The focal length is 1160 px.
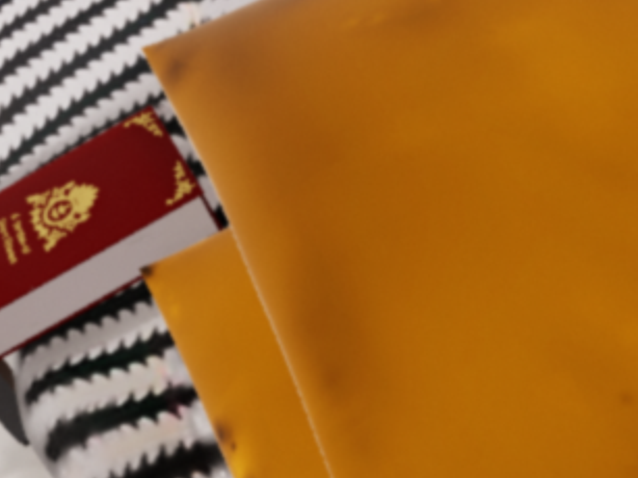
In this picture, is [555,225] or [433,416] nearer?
[433,416]

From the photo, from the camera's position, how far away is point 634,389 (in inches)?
19.70

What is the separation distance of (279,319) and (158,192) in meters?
0.463

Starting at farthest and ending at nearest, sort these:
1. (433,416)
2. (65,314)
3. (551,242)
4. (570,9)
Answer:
(65,314) > (570,9) > (551,242) > (433,416)

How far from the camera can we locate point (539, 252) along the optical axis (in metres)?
0.539

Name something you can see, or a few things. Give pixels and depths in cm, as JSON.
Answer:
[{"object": "orange pillow", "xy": [402, 161], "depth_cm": 59.6}, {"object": "red hardcover book", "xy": [127, 181], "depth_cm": 104.6}]

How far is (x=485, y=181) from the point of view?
571mm

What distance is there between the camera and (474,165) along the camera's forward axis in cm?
58.0

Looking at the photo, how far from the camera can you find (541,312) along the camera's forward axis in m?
0.521

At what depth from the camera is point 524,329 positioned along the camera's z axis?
51.8 centimetres

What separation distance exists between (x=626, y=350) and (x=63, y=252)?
610mm

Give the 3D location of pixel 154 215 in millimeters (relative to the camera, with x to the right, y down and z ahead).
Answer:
(-142, -21, 997)

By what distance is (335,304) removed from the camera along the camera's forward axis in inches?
21.86

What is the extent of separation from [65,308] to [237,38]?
1.157 ft

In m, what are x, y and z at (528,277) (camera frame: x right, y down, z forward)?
(0.093, 0.017, 0.532)

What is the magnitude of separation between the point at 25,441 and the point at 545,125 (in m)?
1.044

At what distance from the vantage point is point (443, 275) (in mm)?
542
